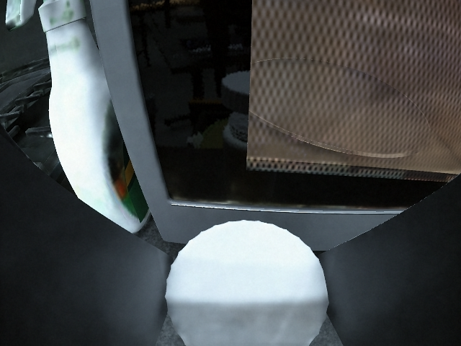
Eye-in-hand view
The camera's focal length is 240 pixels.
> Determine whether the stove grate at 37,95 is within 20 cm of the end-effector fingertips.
No.
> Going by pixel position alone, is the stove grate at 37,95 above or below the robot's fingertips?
Above.
